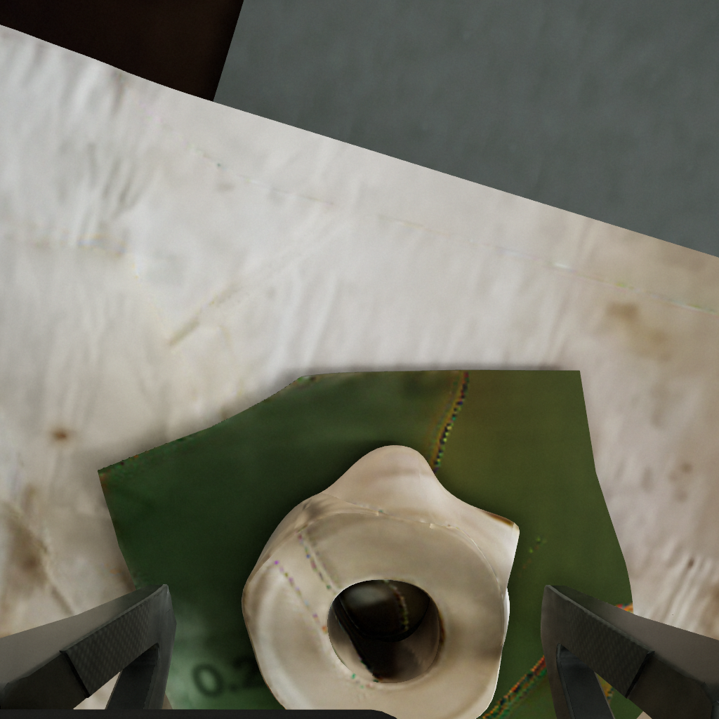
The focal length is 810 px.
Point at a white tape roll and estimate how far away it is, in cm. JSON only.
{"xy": [346, 557], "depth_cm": 17.2}
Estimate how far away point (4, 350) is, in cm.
18.4
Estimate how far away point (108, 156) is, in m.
0.17
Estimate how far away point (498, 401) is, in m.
0.18
